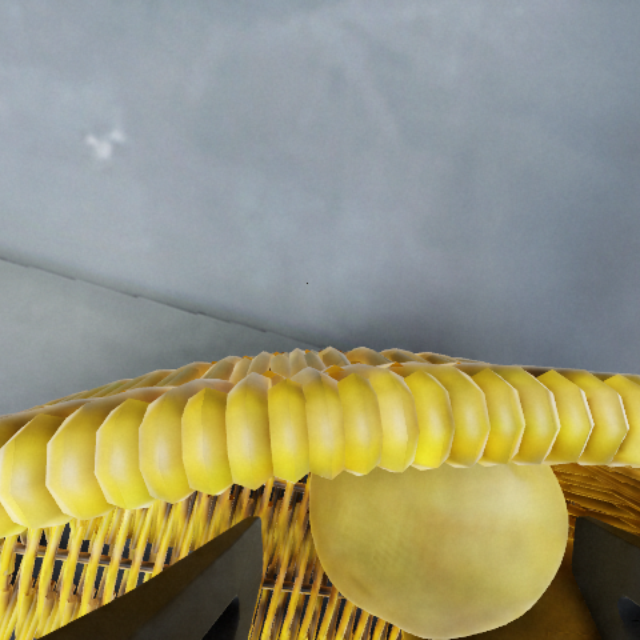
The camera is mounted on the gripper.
Could you estimate how far the spot at (607, 476) is from the fingertips of the gripper? Reply in plain English.

The separation between the fingertips and the spot at (607, 476) measures 2.0 inches.

how far sideways is the spot at (238, 498) from the tool tip
Reply in plain English.

The lateral offset of the spot at (238, 498) from the gripper fingertips is 1.9 inches to the left.

What depth does the camera see the spot at (238, 498) at? Reply in plain English.

Measured from the camera, the spot at (238, 498) is 4.1 inches away.

